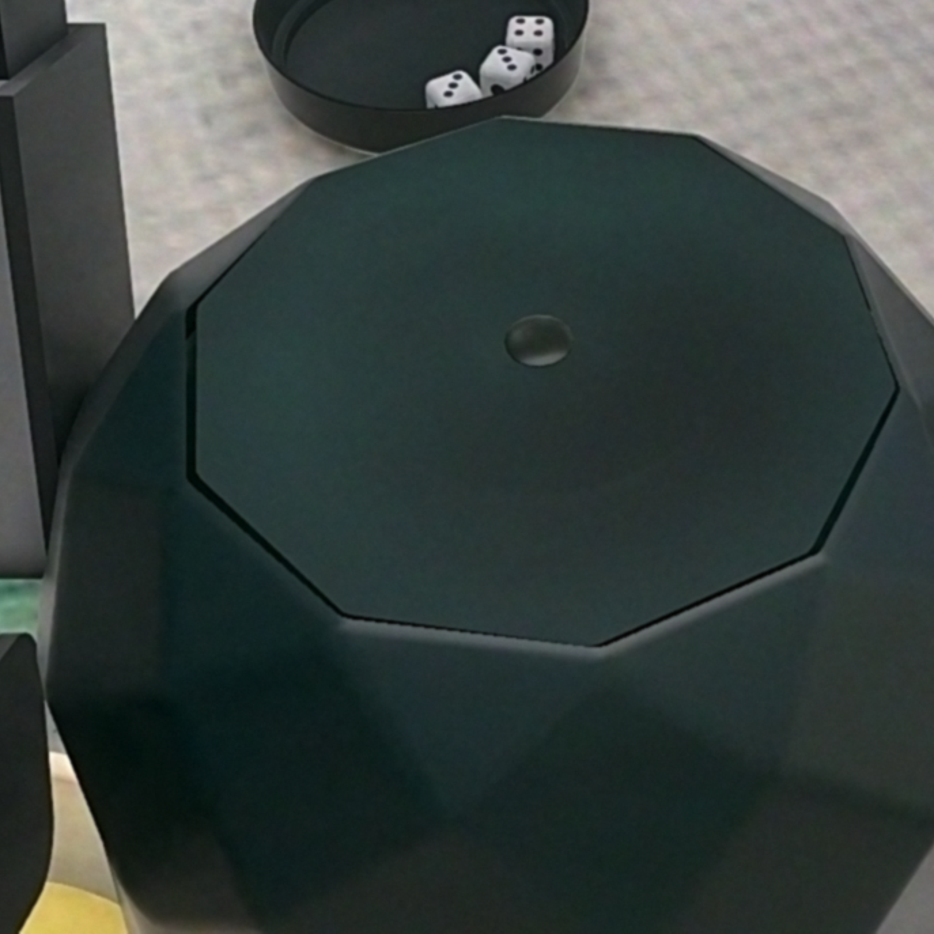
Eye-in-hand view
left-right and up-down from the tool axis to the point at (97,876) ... left by 6.8 cm / down by 6.6 cm
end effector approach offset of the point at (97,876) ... 8.4 cm
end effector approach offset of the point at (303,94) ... 28.1 cm
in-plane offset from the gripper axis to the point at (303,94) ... left by 6.9 cm / up by 1.8 cm
